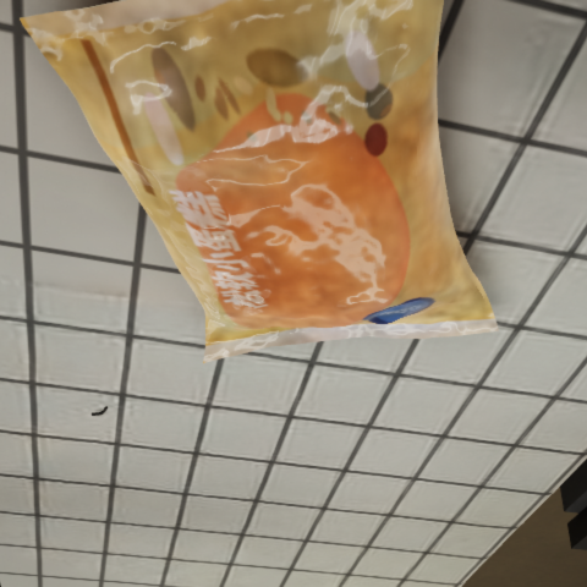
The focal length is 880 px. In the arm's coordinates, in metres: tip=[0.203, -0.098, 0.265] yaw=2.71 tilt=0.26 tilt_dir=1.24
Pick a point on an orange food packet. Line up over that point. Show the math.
Orange food packet: pixel (339, 103)
Where the gripper would land: above the image
Gap right in the image ≈ -0.006 m
Gap up in the image ≈ -0.051 m
Image right, in the arm's axes = (cos(yaw), sin(yaw)) = (cos(2.71), sin(2.71)) = (-0.908, 0.418)
Image up, in the arm's axes = (-sin(yaw), cos(yaw)) = (-0.418, -0.908)
Move = gap right * image right + gap up * image up = -0.006 * (-0.908, 0.418) + (-0.051) * (-0.418, -0.908) = (0.027, 0.044) m
New position = tip + move = (0.203, -0.098) + (0.027, 0.044) = (0.230, -0.054) m
Distance to move = sqrt(0.027^2 + 0.044^2) = 0.052 m
Lined up already (within 0.02 m)? 0.052 >= 0.02, so no
